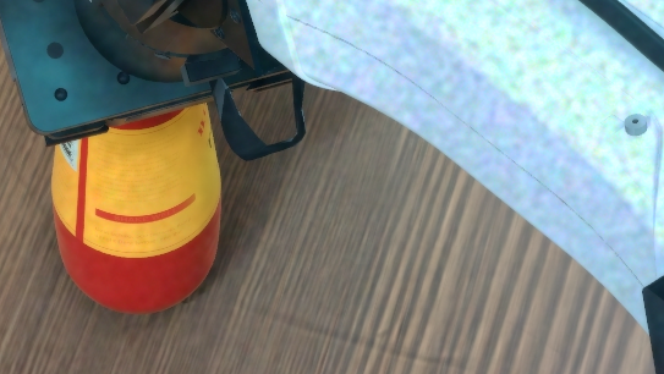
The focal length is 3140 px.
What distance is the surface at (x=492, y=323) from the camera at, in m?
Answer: 1.160 m
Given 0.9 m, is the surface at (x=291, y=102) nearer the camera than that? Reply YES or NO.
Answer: NO
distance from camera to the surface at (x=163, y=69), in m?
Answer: 0.927 m
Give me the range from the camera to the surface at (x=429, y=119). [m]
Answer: 0.739 m
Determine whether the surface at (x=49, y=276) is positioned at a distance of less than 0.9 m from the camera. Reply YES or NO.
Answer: NO
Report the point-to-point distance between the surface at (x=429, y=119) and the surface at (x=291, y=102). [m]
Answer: 0.468 m
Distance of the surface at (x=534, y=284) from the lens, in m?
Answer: 1.170 m
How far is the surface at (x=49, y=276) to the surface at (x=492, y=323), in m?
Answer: 0.165 m
